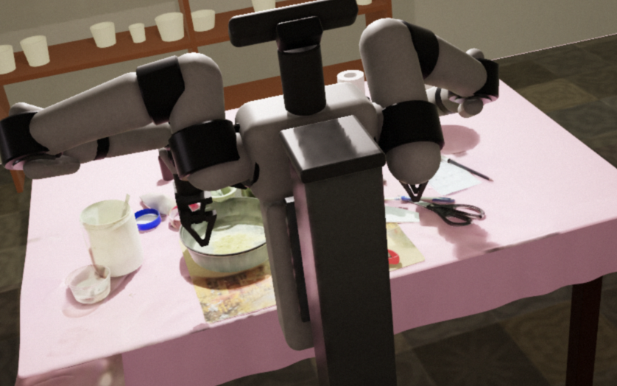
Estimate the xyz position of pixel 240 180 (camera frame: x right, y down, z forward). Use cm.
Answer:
(-9.7, -1.8, 112.4)

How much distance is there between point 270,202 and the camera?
1153 millimetres

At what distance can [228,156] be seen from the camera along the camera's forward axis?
1085 mm

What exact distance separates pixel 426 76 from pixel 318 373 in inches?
19.40

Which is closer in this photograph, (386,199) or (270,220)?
(270,220)

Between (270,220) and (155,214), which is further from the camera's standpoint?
(155,214)

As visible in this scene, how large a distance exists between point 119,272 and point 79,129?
66.9cm

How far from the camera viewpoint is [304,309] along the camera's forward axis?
121.7cm

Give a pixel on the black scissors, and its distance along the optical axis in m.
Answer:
(443, 211), 1.792 m

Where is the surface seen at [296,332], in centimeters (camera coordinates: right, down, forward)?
(-1.9, 22.2, 125.9)

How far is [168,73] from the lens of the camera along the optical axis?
42.92 inches

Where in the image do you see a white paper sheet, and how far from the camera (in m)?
[392, 211], 1.811 m

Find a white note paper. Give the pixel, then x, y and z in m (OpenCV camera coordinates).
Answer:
(450, 177), at (0.346, -0.037, 1.924)

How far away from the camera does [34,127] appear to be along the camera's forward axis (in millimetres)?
1114

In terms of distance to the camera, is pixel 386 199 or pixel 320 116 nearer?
pixel 320 116

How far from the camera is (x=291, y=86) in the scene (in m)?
1.08

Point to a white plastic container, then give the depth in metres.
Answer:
(121,229), 1.668 metres

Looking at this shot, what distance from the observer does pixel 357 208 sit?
100.8cm

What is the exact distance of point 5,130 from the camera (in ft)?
3.66

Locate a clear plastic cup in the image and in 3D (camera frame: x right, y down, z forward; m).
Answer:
[81, 285], at (-0.487, 0.198, 1.681)

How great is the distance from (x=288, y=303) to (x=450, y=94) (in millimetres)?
468

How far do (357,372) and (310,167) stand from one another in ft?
1.14
